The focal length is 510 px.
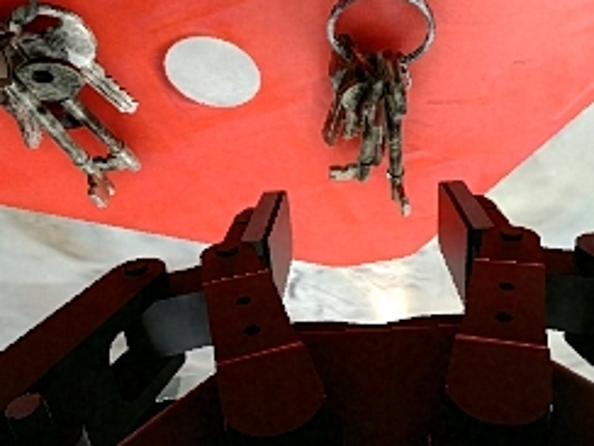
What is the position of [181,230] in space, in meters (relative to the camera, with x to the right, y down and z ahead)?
(-0.063, 0.004, 0.296)

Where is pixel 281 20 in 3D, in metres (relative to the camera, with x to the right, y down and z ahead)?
(-0.004, -0.065, 0.167)

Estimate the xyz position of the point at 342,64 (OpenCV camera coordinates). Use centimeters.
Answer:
(1.6, -5.3, 17.1)

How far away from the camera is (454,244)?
0.13m

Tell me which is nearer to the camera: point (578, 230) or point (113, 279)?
point (113, 279)

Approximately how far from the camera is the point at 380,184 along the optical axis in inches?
9.54

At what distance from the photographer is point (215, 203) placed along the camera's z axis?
0.27 meters

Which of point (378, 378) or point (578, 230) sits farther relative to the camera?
point (578, 230)

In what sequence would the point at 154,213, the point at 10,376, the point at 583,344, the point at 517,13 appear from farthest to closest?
1. the point at 154,213
2. the point at 517,13
3. the point at 583,344
4. the point at 10,376

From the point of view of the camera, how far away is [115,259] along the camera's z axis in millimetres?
1411

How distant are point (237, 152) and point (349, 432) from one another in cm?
17.7

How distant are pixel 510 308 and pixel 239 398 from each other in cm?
4.2

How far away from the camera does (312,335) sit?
0.282ft

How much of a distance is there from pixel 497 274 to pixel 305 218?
0.19m

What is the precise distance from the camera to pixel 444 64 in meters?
0.18

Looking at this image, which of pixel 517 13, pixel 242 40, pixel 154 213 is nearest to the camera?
pixel 517 13

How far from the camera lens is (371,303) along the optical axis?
5.189ft

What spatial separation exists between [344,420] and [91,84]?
16.7 centimetres

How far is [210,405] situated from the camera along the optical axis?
0.242 feet

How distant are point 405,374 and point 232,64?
2.485ft

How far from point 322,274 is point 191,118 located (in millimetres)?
1220

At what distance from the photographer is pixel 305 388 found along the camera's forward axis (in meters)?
0.06

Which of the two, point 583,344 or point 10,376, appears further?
point 583,344
